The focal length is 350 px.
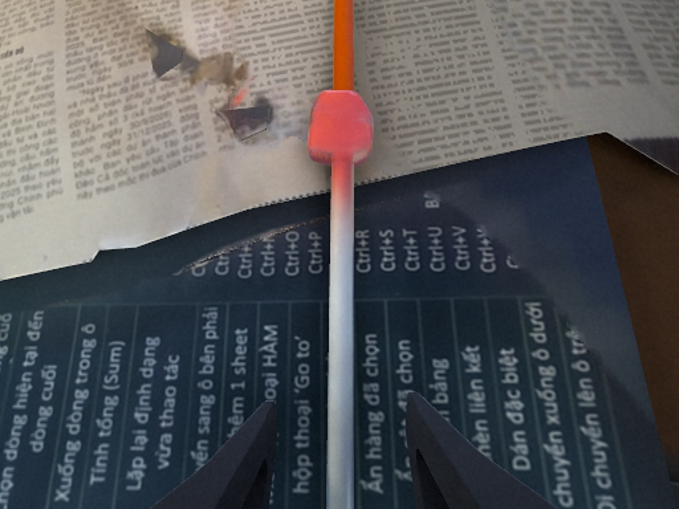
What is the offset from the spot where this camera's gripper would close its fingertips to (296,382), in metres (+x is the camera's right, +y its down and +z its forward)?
(-0.016, -0.001, 0.022)

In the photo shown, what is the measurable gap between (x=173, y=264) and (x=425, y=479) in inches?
4.57

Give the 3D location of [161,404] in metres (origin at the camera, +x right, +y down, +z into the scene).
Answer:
(-0.065, 0.055, 0.129)

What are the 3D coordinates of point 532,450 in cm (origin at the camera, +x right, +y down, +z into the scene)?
(6.4, 6.5, 11.7)

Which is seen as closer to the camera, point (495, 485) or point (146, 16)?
point (495, 485)

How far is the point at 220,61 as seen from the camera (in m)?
0.14

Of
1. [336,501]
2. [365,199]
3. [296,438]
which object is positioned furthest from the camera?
[365,199]

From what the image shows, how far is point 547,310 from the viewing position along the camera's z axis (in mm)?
128

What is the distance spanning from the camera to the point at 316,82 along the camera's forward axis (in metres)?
0.14

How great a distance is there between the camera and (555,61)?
145 millimetres

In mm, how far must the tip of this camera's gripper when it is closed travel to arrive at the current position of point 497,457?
57

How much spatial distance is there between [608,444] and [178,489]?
130 mm

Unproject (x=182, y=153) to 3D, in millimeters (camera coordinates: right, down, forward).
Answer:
(-60, -39, 136)

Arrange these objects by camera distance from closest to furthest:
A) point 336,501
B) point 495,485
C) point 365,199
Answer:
point 495,485 < point 336,501 < point 365,199

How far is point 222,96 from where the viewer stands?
0.460 ft

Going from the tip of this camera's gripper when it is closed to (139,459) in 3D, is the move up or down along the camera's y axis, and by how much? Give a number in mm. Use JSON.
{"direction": "down", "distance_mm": 25}

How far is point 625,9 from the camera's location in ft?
0.52

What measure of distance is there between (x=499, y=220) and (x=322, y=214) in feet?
0.23

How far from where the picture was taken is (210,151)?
0.14 m

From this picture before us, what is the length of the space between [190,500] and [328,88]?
0.14 metres

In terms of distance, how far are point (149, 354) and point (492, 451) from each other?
0.418 ft

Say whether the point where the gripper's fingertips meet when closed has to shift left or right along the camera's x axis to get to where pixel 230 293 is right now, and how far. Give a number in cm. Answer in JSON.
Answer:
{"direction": "left", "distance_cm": 4.3}

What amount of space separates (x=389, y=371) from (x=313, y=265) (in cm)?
4.8

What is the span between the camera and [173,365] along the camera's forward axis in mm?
133

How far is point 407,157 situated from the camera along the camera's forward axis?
0.13m

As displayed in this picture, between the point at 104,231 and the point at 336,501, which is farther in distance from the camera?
the point at 104,231
